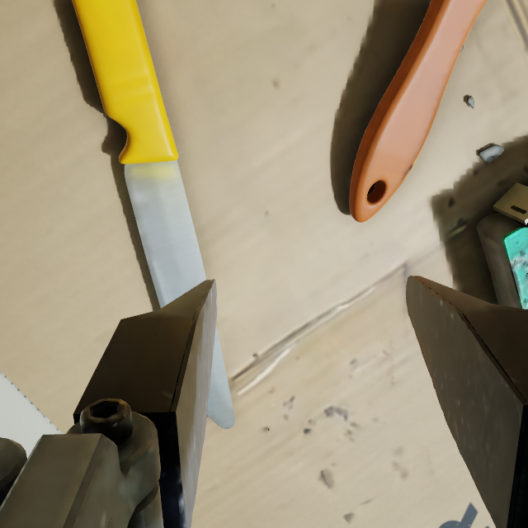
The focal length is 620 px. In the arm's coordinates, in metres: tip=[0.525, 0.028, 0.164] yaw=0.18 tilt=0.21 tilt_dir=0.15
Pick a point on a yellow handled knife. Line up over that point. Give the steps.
Yellow handled knife: pixel (143, 153)
Where the gripper would land: (223, 170)
Error right in the image ~ -0.031 m
Error up in the image ~ 0.011 m
Image right, in the arm's axes = (cos(yaw), sin(yaw)) = (cos(0.18), sin(0.18)) = (0.984, 0.179)
Image up, in the arm's axes = (-sin(yaw), cos(yaw)) = (-0.179, 0.984)
Move = error right * image right + error up * image up = -0.031 * (0.984, 0.179) + 0.011 * (-0.179, 0.984) = (-0.032, 0.005) m
Goal = tip + move = (0.525, 0.028) + (-0.032, 0.005) = (0.493, 0.033) m
Length of the move = sqrt((-0.032)**2 + 0.005**2) = 0.032 m
Already lined up (within 0.02 m)? 0.032 >= 0.02, so no
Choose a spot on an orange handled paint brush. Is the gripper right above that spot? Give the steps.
Orange handled paint brush: pixel (402, 138)
Where the gripper would land: (223, 170)
Error right in the image ~ 0.069 m
Error up in the image ~ 0.012 m
Image right, in the arm's axes = (cos(yaw), sin(yaw)) = (cos(0.18), sin(0.18)) = (0.984, 0.179)
Image up, in the arm's axes = (-sin(yaw), cos(yaw)) = (-0.179, 0.984)
Move = error right * image right + error up * image up = 0.069 * (0.984, 0.179) + 0.012 * (-0.179, 0.984) = (0.066, 0.024) m
Goal = tip + move = (0.525, 0.028) + (0.066, 0.024) = (0.591, 0.052) m
Length of the move = sqrt(0.066**2 + 0.024**2) = 0.070 m
Lined up (within 0.02 m)? 0.070 >= 0.02, so no
